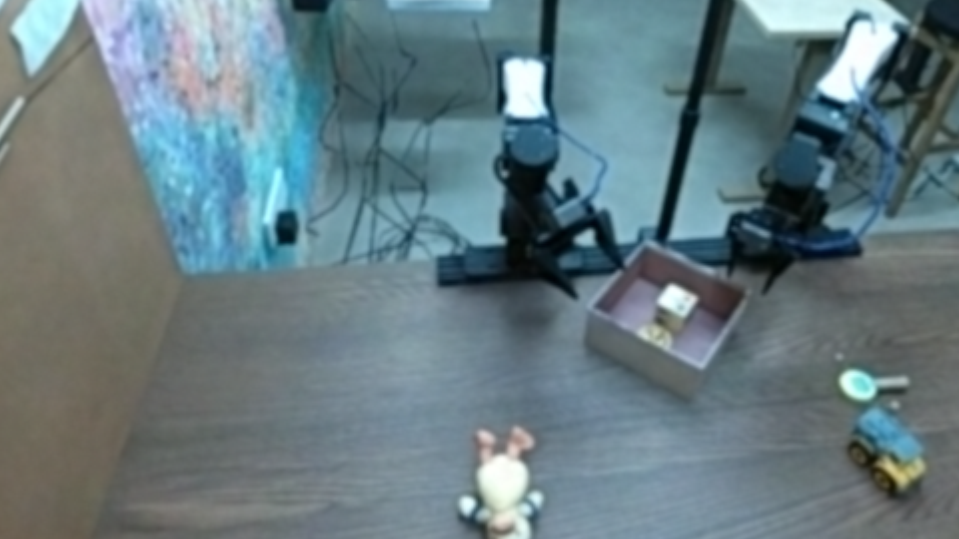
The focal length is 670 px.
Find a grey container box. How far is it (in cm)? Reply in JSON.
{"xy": [608, 328], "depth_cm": 100.7}
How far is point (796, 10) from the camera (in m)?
2.159
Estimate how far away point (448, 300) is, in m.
1.120
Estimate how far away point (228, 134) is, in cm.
141.8
